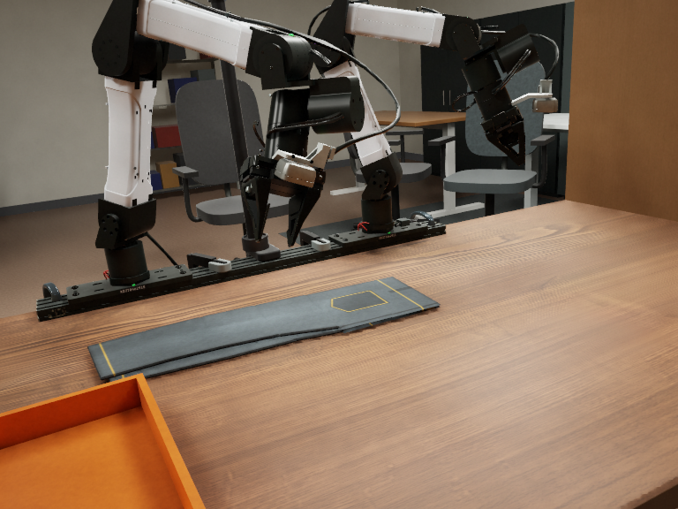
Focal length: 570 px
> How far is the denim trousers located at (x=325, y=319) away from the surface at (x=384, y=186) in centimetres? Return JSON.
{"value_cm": 39.3}
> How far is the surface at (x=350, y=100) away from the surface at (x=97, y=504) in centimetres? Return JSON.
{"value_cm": 51.9}
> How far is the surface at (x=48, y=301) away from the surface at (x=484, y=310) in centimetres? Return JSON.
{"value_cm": 69.9}
